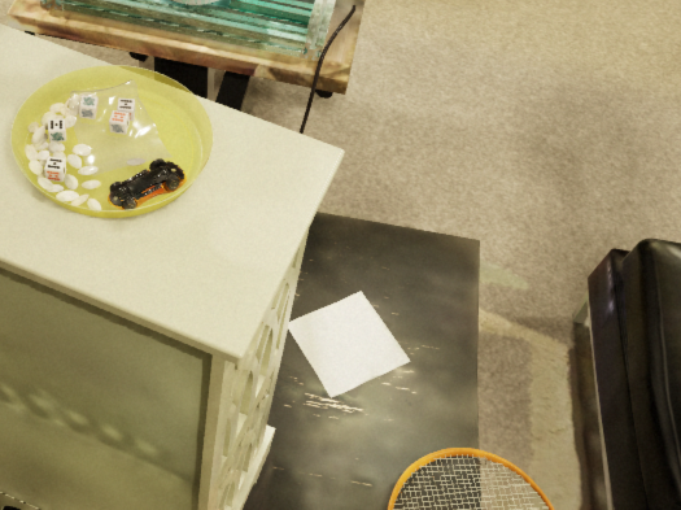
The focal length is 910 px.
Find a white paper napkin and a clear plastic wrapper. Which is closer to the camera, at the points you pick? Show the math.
White paper napkin: pixel (352, 334), depth ≈ 164.6 cm
Clear plastic wrapper: pixel (113, 129), depth ≈ 85.9 cm
Depths: 85.9 < 164.6
Answer: clear plastic wrapper
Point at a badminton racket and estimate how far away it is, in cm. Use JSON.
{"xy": [432, 456], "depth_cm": 151.1}
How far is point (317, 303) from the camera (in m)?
1.679
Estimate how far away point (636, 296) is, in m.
1.864
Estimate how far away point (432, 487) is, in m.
1.492
